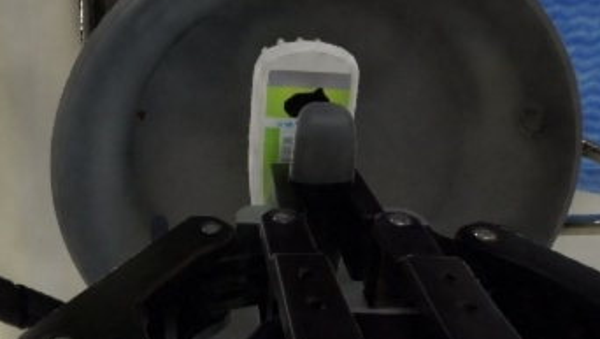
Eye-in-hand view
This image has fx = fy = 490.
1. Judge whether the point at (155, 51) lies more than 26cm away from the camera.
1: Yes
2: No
2: No
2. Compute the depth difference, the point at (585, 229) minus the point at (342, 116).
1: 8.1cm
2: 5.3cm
1: 8.1cm
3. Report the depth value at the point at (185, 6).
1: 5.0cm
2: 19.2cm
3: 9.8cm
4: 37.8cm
2: 19.2cm
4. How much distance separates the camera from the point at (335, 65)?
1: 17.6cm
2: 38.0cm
1: 17.6cm
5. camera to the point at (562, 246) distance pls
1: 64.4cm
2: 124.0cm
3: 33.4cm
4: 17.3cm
3: 33.4cm
